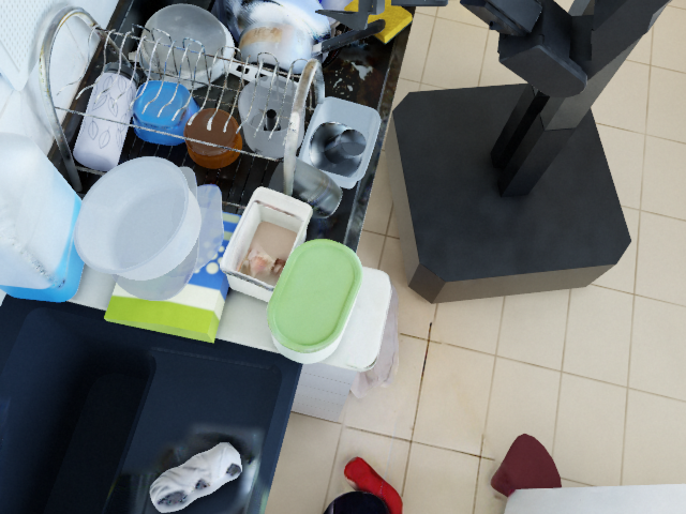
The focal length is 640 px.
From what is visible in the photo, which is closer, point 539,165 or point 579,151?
point 539,165

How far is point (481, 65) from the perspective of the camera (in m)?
2.252

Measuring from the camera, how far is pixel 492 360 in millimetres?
1879

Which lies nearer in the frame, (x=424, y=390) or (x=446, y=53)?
(x=424, y=390)

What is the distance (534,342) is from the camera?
6.252 ft

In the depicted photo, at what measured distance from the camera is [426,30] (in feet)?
7.525

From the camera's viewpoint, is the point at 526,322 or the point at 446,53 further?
the point at 446,53

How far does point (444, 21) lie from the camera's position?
2.312m

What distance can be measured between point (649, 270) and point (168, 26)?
1609 millimetres

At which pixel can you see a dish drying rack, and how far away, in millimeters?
[299, 101], 888 millimeters

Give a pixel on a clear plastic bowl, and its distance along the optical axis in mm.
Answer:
(142,212), 985 mm

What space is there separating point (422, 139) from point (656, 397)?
1.021 meters

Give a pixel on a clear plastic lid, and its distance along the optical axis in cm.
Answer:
(166, 282), 91.8 cm

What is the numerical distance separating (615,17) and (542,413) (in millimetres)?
1226

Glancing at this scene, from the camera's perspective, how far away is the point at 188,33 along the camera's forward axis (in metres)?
1.150

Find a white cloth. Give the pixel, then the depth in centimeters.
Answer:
(214, 464), 92.6 centimeters

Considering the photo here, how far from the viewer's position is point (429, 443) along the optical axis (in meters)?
1.785

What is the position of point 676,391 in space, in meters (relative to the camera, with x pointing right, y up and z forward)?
(0.985, -0.397, 1.877)

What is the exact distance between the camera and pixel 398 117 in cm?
187.6

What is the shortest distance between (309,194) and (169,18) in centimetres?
44.5

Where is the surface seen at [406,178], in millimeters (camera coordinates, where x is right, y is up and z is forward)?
(181, 224, 1806)
